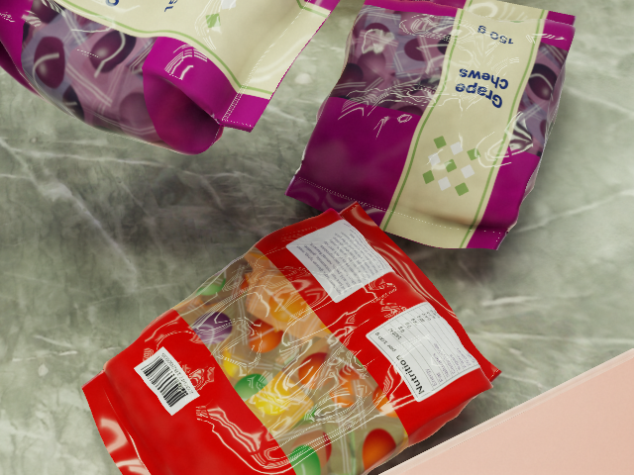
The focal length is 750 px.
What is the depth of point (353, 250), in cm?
38.3
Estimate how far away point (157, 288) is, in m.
0.454
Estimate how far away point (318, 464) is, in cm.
33.6
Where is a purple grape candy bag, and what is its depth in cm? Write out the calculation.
Location: (427, 75)
Edges: (339, 78), (545, 145)
Apparent span = √((545 - 339)² + (145 - 78)²) = 217 px
Real span ≈ 12.2 cm
Depth = focal length · real span / apparent span = 750 · 12.2 / 217 = 42.2 cm
